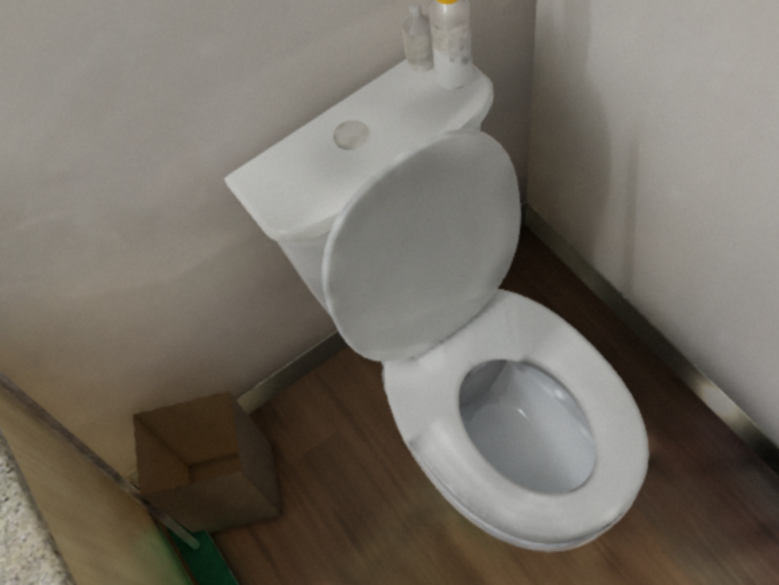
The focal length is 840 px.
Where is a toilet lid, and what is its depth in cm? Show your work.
Position in the image: (440, 215)
Opposite edges: (330, 314), (515, 176)
Apparent span = √((515 - 330)² + (314 - 176)²) = 231 px
Physical span ≈ 37.6 cm
Depth = focal length × physical span / apparent span = 840 × 37.6 / 231 = 136.7 cm
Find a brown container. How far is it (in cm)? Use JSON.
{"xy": [212, 424], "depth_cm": 181.9}
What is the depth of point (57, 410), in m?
1.582
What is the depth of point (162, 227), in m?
1.381
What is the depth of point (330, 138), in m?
1.349
